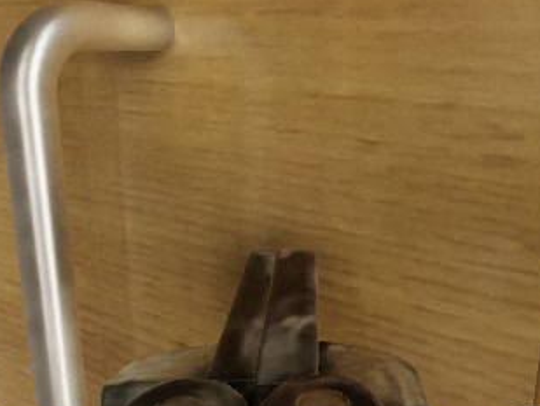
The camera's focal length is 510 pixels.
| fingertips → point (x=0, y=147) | 8.8 cm |
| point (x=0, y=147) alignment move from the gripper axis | left: 7.4 cm, then up: 1.9 cm |
